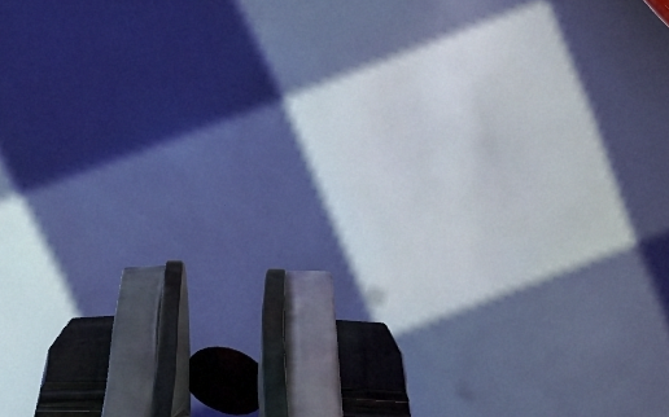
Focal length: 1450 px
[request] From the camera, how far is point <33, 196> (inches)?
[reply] about 9.0 inches
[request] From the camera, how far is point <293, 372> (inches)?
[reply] about 5.4 inches
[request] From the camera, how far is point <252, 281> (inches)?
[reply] about 9.1 inches
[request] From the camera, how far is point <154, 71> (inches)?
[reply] about 9.0 inches
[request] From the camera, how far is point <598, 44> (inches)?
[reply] about 9.0 inches
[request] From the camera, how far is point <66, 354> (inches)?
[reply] about 5.7 inches
